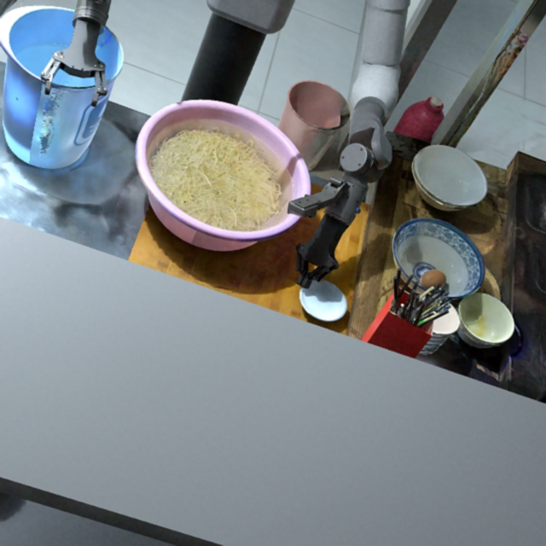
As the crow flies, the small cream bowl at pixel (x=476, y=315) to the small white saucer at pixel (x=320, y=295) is 1 foot.
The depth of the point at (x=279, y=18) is 7 feet.
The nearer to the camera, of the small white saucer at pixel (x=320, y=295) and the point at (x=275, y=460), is the point at (x=275, y=460).
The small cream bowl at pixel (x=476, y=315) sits 7 feet from the camera.
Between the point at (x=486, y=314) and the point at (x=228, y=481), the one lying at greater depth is the point at (x=486, y=314).
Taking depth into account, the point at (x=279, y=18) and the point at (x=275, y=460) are 4 feet apart.
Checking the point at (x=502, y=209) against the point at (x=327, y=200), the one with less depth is the point at (x=327, y=200).
